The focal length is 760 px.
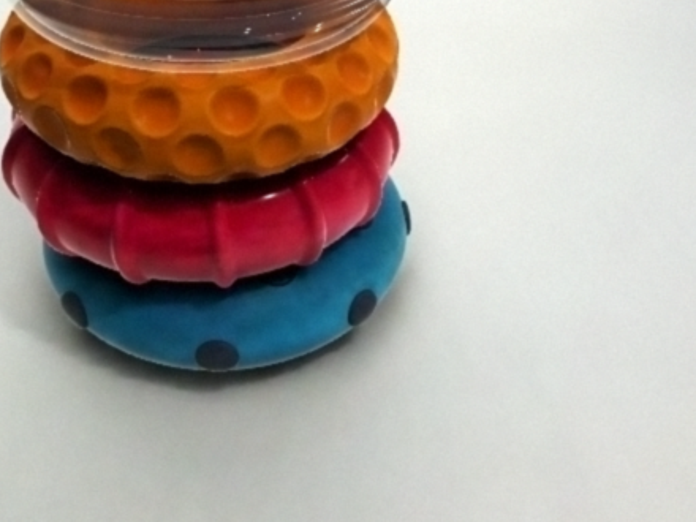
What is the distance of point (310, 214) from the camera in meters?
0.163

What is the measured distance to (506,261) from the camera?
22.5 cm

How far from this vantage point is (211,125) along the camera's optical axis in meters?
0.141

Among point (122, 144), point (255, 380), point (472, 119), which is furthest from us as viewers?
point (472, 119)

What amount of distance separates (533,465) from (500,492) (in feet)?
0.037

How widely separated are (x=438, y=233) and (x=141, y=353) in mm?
98

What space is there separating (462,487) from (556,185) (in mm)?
121

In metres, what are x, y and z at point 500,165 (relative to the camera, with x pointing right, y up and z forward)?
(0.052, 0.033, 0.261)

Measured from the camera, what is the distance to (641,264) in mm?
226

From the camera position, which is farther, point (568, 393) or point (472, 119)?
point (472, 119)

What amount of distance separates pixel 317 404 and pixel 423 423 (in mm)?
26

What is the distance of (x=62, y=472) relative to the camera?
169 millimetres

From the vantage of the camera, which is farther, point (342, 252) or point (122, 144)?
point (342, 252)

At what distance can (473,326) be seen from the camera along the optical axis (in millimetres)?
205

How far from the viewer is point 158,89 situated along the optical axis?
0.142 meters

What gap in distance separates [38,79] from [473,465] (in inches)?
4.86

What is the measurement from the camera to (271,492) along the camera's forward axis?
0.167 m

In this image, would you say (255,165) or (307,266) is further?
(307,266)

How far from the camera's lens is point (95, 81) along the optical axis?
0.473 ft

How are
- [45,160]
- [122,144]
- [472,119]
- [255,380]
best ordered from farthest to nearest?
[472,119] → [255,380] → [45,160] → [122,144]

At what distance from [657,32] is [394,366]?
235 mm

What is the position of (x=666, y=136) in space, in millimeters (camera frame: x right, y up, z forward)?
(117, 46, 278)

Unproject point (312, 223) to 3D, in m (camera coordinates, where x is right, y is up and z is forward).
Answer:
(-0.008, 0.008, 0.164)
